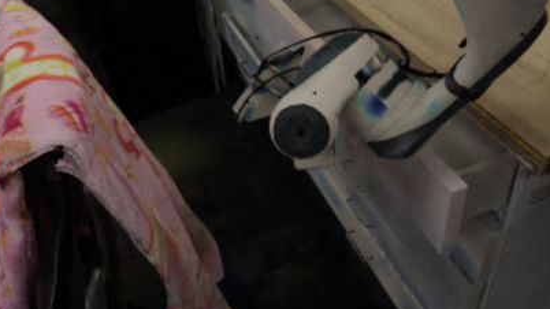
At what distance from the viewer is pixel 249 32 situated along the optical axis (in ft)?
5.716

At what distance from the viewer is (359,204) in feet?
4.145

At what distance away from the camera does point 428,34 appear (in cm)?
76.7

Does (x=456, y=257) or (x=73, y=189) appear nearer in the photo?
(x=73, y=189)

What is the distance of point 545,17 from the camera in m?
0.454

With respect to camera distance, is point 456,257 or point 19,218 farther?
point 456,257

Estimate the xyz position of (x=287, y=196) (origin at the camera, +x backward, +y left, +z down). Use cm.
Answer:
(-172.4, -4.6, 15.1)

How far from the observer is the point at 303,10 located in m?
1.213

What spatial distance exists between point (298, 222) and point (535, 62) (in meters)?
1.058

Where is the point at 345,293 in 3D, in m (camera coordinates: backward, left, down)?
(-1.423, -0.208, 0.412)

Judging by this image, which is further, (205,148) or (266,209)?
(205,148)

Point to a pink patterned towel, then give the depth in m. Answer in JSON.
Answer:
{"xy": [55, 101], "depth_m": 0.491}

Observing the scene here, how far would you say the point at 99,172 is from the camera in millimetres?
517

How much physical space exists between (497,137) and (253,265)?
104.7 centimetres

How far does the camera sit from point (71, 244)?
0.516m

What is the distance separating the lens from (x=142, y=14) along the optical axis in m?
1.879

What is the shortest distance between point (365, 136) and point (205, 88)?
1691 millimetres

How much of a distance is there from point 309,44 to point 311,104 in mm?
386

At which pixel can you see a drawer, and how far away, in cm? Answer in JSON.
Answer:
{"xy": [394, 286], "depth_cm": 121.1}
